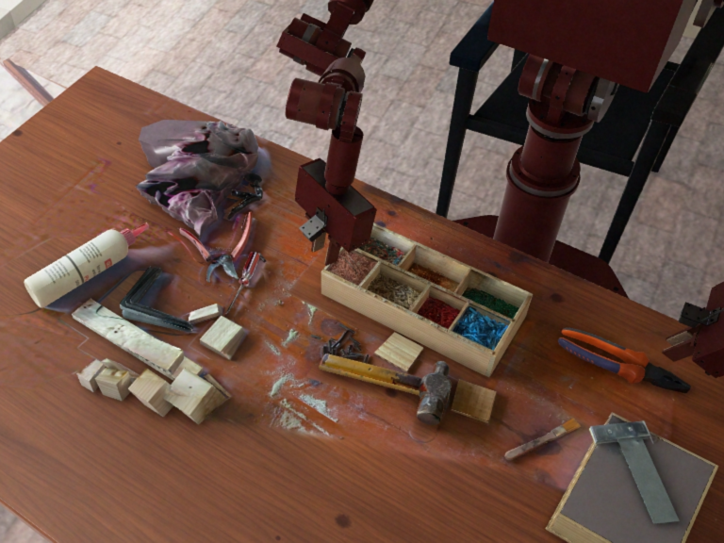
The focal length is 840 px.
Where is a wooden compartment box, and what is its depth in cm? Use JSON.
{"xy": [463, 350], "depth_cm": 131.7}
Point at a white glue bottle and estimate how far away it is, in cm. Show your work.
Pixel: (55, 276)
Opposite edges: (30, 295), (125, 239)
Apparent span = √((125 - 30)² + (295 - 239)²) = 110 px
True span ≈ 19.1 cm
Depth = focal length × true span / apparent span = 840 × 19.1 / 110 = 145.9 cm
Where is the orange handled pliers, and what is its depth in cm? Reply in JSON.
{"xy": [659, 377], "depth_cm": 129.3}
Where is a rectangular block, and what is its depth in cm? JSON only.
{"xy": [605, 497], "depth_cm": 113.7}
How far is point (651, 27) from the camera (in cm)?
129.0
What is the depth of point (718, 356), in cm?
111.0
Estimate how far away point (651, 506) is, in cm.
111.9
